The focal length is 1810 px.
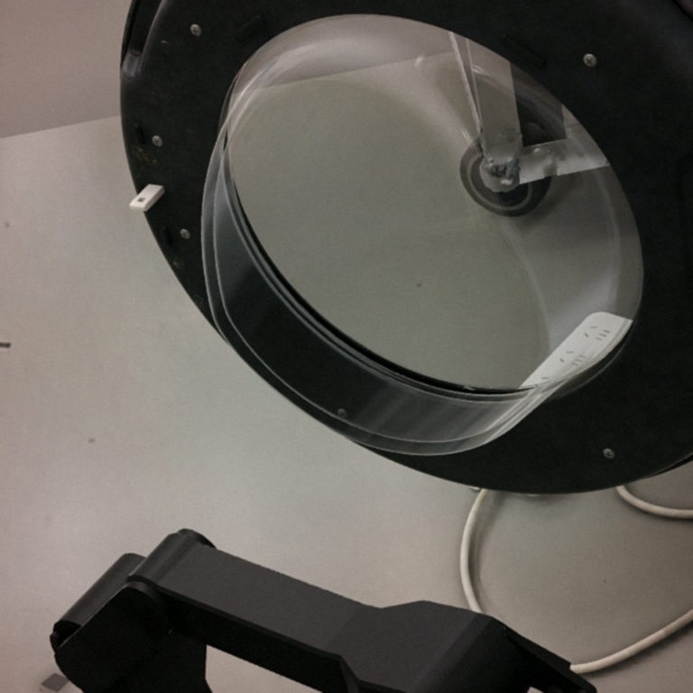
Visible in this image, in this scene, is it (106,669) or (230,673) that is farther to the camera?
(230,673)

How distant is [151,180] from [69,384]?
690 mm

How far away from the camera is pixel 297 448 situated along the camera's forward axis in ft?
5.710

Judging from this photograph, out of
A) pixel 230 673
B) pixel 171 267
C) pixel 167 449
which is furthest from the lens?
pixel 167 449

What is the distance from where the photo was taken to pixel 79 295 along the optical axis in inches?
79.57

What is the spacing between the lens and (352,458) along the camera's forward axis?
1.712 m

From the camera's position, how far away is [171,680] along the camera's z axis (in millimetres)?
1056

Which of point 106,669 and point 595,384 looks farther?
point 595,384

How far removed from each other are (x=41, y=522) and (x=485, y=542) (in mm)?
436

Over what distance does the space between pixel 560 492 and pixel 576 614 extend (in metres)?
0.293

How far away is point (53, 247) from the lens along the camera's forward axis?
2.111 metres

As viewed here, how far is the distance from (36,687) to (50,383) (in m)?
0.429

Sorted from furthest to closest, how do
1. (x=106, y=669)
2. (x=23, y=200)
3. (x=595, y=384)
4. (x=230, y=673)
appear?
(x=23, y=200)
(x=230, y=673)
(x=595, y=384)
(x=106, y=669)

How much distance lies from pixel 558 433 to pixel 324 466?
1.755 feet

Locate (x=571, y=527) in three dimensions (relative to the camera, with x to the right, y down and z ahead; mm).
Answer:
(197, 159, 1583)

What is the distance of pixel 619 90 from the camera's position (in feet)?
3.311

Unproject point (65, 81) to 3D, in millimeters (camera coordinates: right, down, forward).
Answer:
(-379, -357, 2434)

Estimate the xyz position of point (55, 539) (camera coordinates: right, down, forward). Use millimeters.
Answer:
(-275, 182, 1705)

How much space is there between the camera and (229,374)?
185.3cm

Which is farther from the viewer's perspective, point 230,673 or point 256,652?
point 230,673

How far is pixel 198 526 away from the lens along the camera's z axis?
1680 millimetres

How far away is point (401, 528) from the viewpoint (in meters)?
1.624

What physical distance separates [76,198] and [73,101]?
0.804ft
